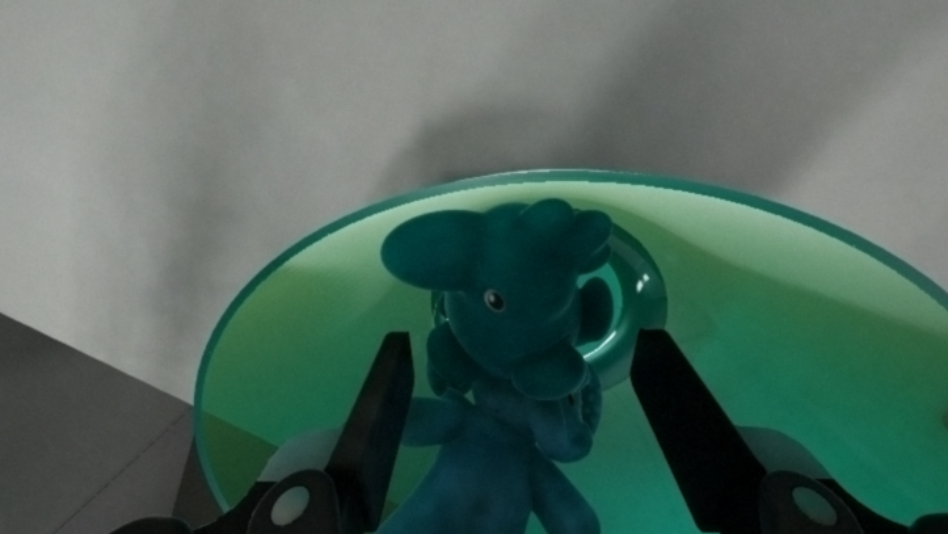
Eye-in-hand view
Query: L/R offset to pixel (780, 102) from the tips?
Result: 8.4 centimeters to the right
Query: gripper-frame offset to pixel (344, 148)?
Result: 6.9 centimeters to the left / 5.0 centimeters up / 5.2 centimeters forward
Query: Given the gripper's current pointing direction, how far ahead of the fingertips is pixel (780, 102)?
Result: 3.3 centimeters
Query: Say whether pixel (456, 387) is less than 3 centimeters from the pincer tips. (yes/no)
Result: no
